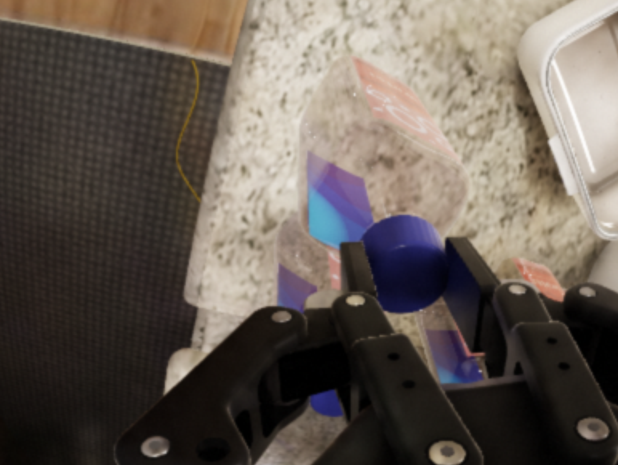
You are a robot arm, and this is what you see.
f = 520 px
The camera sees the surface at (173, 305) at a depth of 161.9 cm.
The surface at (120, 53) lies at roughly 118.6 cm from the camera.
Along the camera's viewing axis, the surface at (10, 125) is 126.8 cm out.
